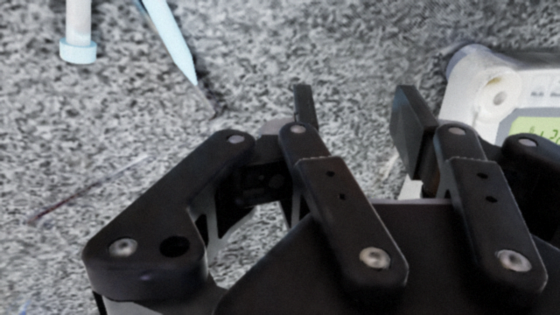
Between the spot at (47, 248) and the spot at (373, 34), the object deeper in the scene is the spot at (47, 248).
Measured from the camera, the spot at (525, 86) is 31.9 cm away.
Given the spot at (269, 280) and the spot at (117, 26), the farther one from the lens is the spot at (117, 26).
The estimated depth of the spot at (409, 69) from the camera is 35.0 cm.
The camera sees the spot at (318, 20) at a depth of 30.9 cm.
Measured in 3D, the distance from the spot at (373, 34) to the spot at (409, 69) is 4.9 cm.
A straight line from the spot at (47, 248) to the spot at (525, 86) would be 42.5 cm long.
